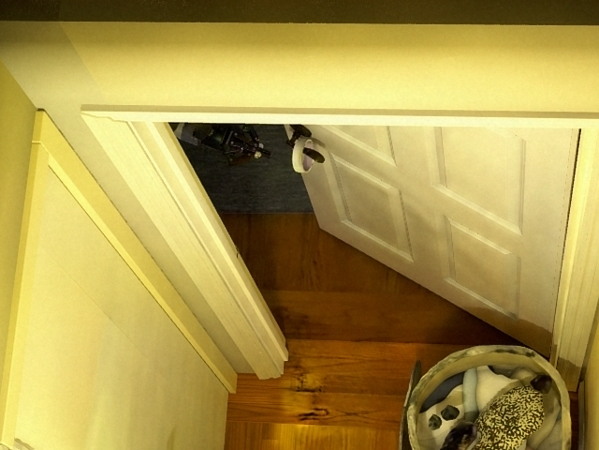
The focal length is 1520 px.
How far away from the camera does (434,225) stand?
3.94 m

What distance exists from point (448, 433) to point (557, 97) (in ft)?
5.93

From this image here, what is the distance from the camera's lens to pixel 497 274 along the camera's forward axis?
4010 millimetres

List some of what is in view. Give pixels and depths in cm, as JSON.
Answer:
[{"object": "speckled garment", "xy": [512, 413], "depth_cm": 403.2}, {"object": "mesh hamper", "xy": [422, 386], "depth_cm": 404.9}]

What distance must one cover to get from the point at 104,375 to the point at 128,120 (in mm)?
707

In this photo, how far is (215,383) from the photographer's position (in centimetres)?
437.7

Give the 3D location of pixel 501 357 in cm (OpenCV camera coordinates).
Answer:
(55.1, 36.2, 413.6)

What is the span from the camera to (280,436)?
453.6 centimetres

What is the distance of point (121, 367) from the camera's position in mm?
3290

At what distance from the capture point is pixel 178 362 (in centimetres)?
386.6

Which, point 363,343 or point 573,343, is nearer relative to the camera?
point 573,343

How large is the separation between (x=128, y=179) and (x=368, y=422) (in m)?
1.81

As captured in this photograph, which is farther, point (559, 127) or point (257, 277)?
point (257, 277)

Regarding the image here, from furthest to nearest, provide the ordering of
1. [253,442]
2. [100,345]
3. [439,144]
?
[253,442], [439,144], [100,345]

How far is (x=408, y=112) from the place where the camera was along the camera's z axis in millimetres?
2533

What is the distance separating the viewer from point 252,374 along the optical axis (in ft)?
15.11

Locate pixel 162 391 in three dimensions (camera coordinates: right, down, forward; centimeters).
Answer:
(-33.4, 40.4, 369.4)

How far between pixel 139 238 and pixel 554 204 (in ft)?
2.98
